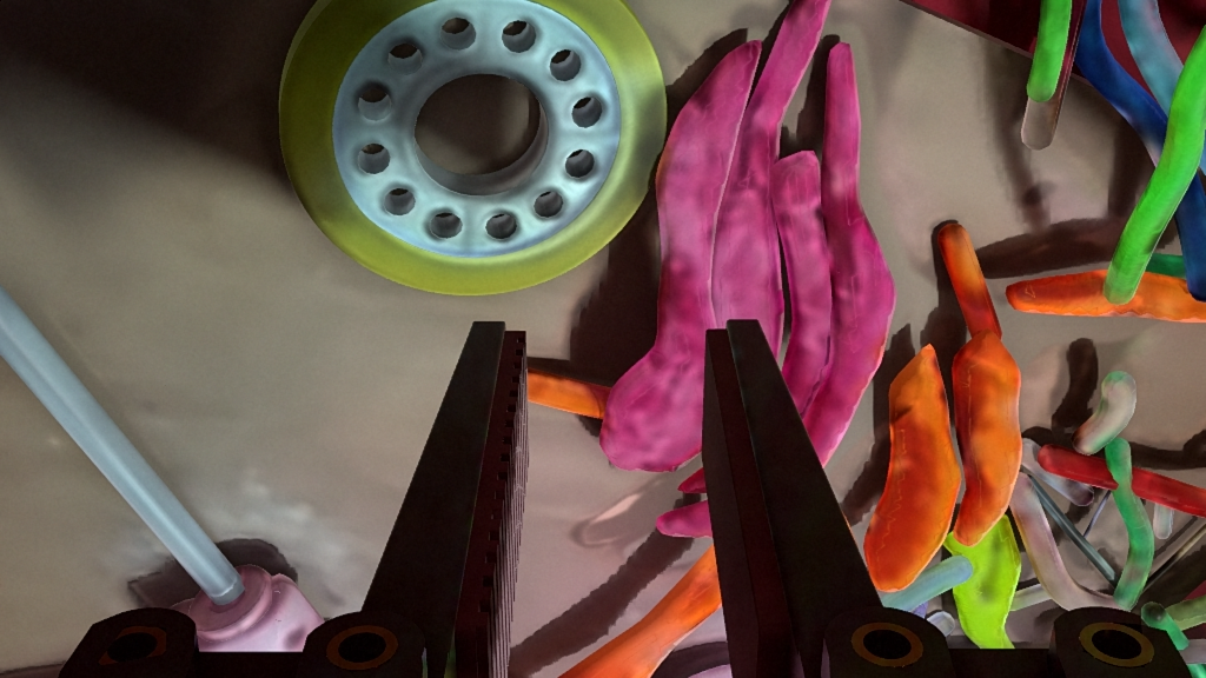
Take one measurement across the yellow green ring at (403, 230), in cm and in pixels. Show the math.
Actual span ~ 6.6 cm
Edges: (281, 147), (663, 147)
Span in the image = 663 - 281 = 382 px
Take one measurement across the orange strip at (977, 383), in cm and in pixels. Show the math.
Actual span ~ 1.4 cm
Edges: (952, 385), (1021, 382)
Span in the image = sqrt((1021 - 952)**2 + (385 - 382)**2) = 69 px
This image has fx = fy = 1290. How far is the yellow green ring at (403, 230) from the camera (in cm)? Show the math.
Distance from the camera = focal length * actual span / span in the image = 1290 * 6.6 / 382 = 22.3 cm
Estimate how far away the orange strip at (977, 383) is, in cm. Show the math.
Distance from the camera = focal length * actual span / span in the image = 1290 * 1.4 / 69 = 26.2 cm
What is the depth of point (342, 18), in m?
0.21
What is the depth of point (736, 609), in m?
0.14
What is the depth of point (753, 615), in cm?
12.6
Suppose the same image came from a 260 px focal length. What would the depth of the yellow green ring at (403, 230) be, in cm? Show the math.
Distance from the camera = focal length * actual span / span in the image = 260 * 6.6 / 382 = 4.5 cm
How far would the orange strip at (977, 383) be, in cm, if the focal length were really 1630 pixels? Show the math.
Distance from the camera = focal length * actual span / span in the image = 1630 * 1.4 / 69 = 33.1 cm
